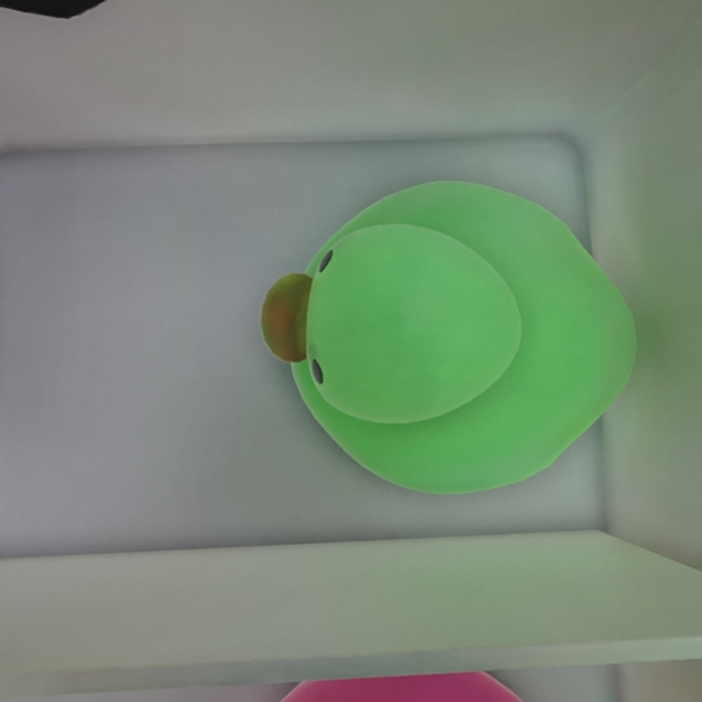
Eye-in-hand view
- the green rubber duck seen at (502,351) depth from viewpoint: 9.3 cm
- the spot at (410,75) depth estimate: 11.4 cm
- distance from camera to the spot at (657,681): 11.8 cm
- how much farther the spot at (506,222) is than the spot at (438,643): 4.8 cm
